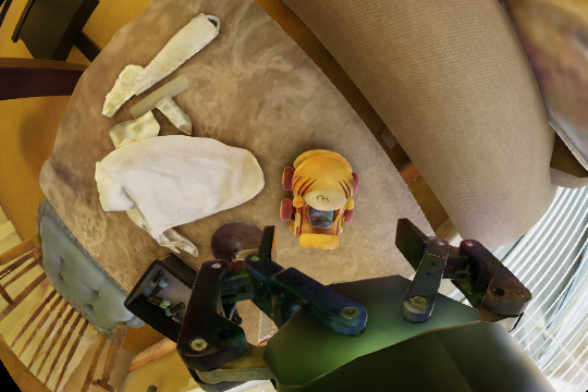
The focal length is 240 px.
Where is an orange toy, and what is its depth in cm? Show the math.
Pixel: (315, 200)
Opposite edges: (315, 248), (323, 150)
Span in the image = sqrt((323 - 315)^2 + (248 - 150)^2) = 98 px
Actual span ≈ 12.0 cm
Depth = focal length * actual span / span in the image = 240 * 12.0 / 98 = 29.4 cm
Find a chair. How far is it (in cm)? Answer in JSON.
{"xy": [110, 366], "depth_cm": 37.5}
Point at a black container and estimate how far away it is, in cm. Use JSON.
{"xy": [157, 318], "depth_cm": 35.2}
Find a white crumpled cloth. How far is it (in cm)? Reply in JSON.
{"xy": [203, 176], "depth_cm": 27.9}
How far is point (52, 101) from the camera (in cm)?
69.6
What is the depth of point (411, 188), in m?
0.810
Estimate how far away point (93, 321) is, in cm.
51.9
